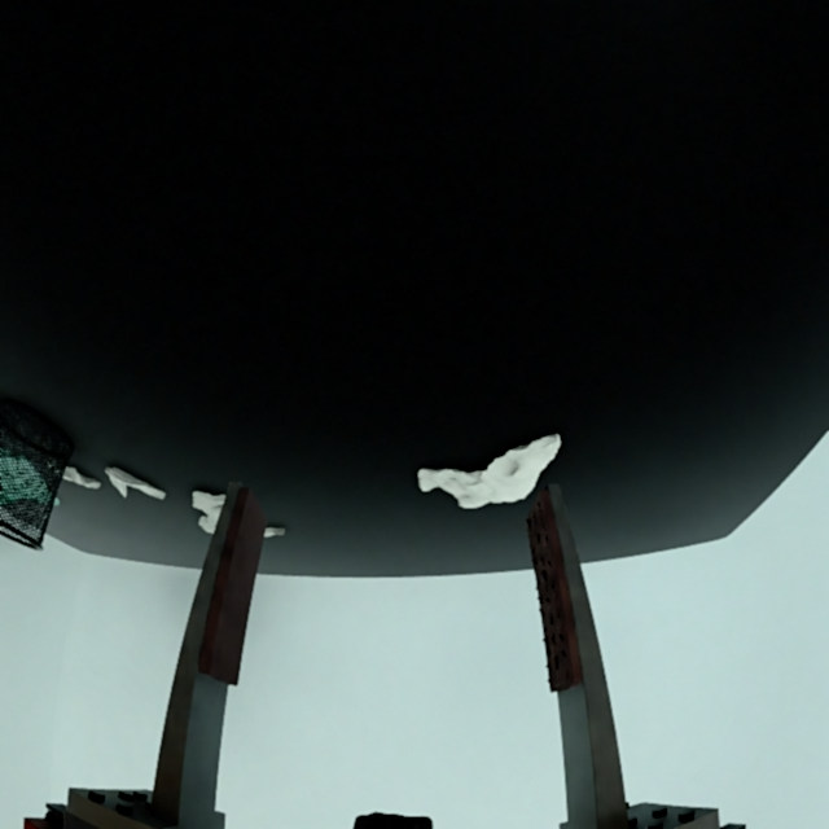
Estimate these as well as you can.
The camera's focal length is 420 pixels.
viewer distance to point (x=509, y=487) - 25.3 cm
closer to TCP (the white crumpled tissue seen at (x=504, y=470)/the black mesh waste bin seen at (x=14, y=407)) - the white crumpled tissue
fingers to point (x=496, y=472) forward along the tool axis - 8.0 cm
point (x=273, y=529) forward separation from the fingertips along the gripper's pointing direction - 11.7 cm
